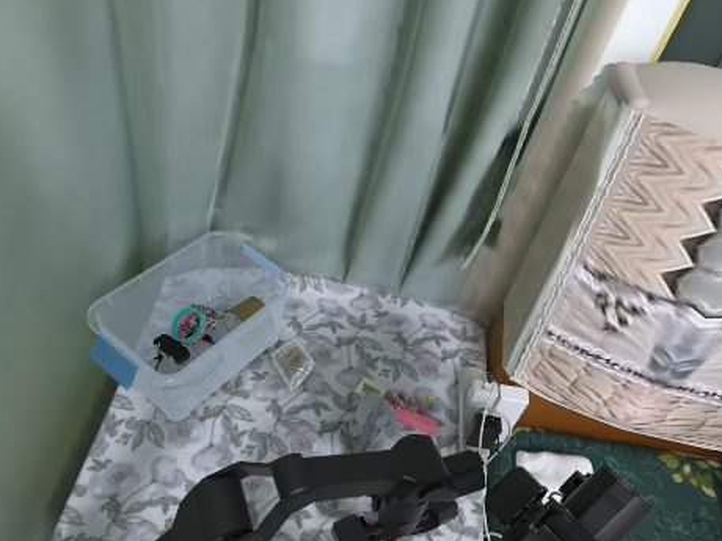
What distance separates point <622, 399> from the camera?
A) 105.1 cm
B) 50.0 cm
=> A
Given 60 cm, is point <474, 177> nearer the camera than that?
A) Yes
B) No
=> B
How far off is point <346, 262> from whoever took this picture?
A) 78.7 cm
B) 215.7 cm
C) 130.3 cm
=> C
